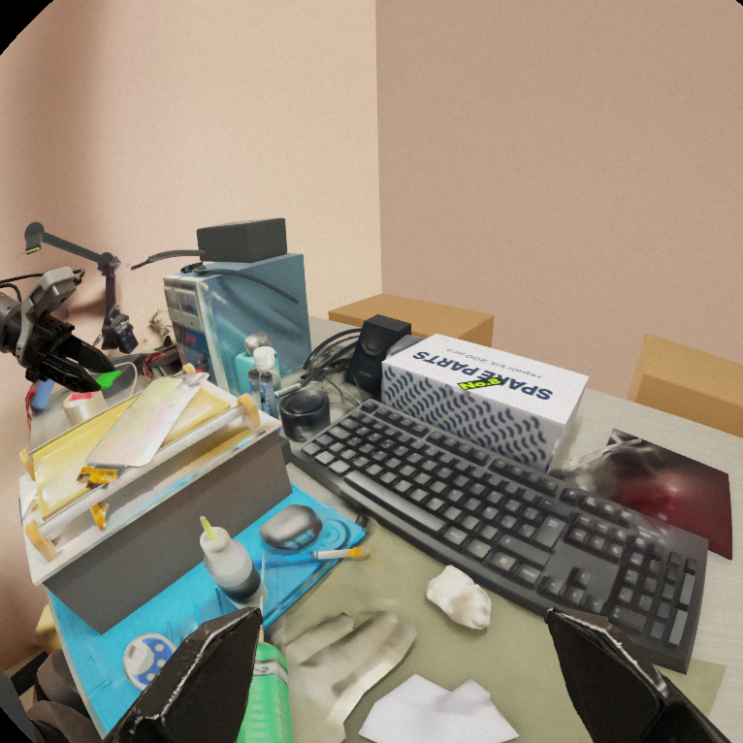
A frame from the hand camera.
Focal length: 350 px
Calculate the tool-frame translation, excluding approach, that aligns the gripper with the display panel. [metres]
left: 0.215 m, then up: 0.022 m
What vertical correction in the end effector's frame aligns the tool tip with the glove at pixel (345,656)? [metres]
down: 0.127 m
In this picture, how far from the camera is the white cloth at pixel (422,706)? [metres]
0.161 m
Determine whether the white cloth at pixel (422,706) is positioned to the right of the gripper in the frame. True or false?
true
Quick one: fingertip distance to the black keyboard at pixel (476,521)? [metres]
0.233 m
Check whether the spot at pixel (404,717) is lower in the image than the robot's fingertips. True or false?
true
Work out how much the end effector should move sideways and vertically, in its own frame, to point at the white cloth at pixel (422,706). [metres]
right: 0.015 m, then down: 0.147 m
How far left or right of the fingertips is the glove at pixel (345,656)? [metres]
left: 0.037 m
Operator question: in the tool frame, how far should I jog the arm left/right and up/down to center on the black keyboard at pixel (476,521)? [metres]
right: 0.071 m, then down: 0.065 m
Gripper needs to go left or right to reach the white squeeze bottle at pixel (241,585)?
left
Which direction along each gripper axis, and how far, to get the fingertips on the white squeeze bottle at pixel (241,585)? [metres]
left: 0.112 m, then down: 0.080 m, then forward: 0.121 m
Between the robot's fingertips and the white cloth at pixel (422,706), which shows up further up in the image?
the robot's fingertips
